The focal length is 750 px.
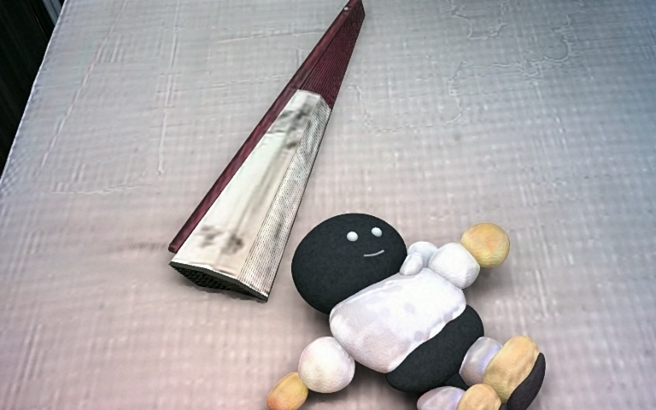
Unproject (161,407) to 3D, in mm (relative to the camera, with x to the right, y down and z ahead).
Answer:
(-108, 132, 489)

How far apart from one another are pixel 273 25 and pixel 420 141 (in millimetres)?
208

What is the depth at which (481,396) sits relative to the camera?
1.422 ft

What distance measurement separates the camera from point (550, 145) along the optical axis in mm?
597

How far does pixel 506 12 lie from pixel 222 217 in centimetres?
34.4

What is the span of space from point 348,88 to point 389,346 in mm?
281

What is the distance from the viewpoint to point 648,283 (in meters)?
0.513

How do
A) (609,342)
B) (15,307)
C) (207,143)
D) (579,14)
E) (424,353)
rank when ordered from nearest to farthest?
(424,353) < (609,342) < (15,307) < (207,143) < (579,14)

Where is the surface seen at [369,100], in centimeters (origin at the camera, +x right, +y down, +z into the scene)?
(3.6, -9.0, 64.8)

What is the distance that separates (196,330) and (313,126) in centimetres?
19.4

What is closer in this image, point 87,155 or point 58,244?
point 58,244

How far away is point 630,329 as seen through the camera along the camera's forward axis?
49.3 cm

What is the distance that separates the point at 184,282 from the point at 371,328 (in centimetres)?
16.3

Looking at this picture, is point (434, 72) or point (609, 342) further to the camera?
point (434, 72)

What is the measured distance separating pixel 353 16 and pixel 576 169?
252 millimetres

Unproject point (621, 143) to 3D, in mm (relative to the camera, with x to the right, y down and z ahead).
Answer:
(231, -48, 591)

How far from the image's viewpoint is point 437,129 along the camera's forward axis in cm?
61.9

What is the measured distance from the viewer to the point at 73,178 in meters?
0.623

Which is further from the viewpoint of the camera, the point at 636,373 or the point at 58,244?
the point at 58,244

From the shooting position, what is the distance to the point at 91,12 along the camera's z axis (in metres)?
0.763

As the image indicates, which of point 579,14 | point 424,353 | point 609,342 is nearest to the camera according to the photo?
point 424,353

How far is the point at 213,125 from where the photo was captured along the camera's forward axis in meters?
0.646

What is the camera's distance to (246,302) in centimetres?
53.3
